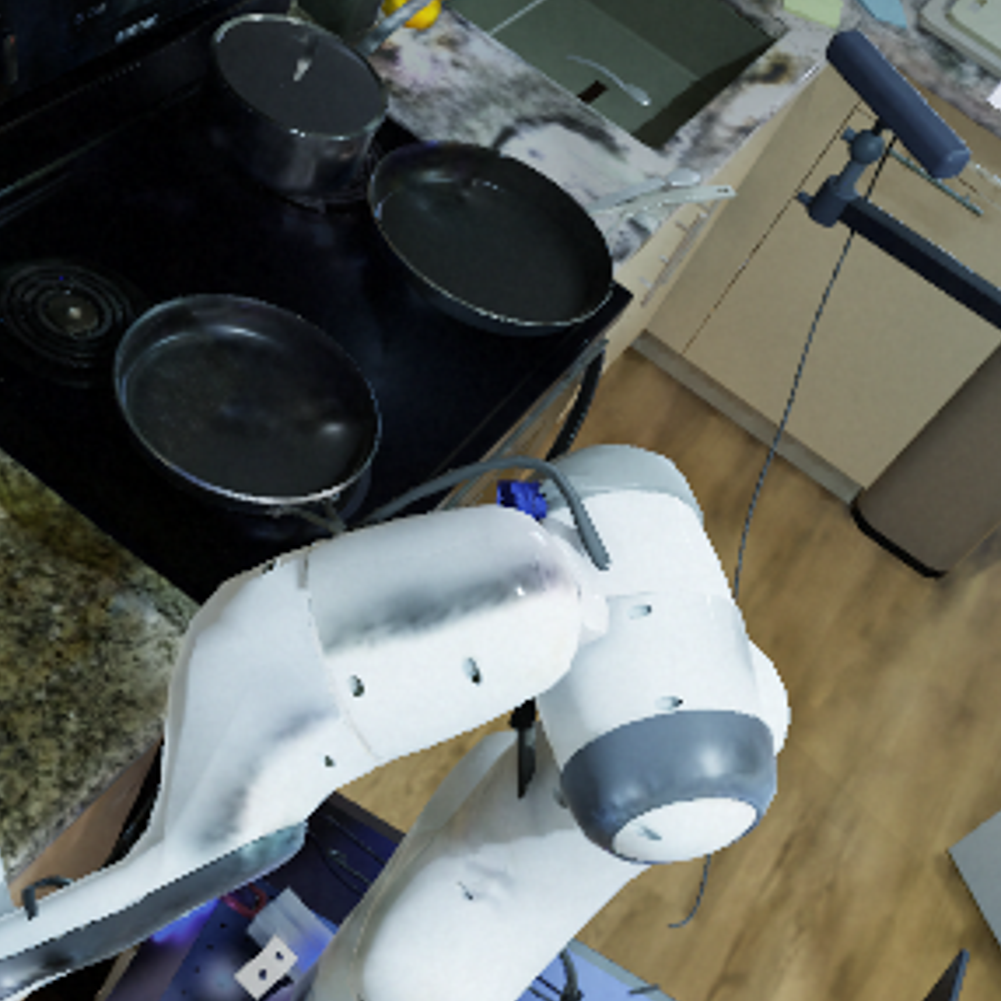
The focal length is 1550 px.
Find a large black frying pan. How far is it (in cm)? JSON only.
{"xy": [313, 418], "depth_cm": 159.9}
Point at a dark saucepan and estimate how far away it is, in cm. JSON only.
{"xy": [306, 169], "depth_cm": 177.6}
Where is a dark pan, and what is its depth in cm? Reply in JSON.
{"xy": [446, 225], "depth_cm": 187.4}
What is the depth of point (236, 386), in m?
1.59
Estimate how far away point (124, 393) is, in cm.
152.4
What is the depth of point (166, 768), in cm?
73.0
